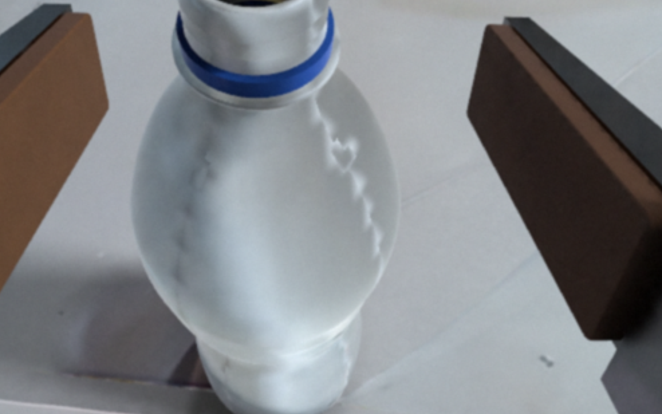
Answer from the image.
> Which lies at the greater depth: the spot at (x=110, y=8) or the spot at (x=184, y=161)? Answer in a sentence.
My answer is the spot at (x=110, y=8).
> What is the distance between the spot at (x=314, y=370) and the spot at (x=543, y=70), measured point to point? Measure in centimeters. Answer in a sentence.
It's about 18.8 centimeters.
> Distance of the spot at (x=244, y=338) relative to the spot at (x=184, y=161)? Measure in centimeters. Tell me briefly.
Roughly 5.8 centimeters in a straight line.
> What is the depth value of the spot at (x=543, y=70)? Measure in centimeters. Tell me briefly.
Estimated at 6.7 centimeters.
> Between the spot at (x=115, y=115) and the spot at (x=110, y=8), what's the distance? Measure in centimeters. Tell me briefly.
11.4 centimeters or so.
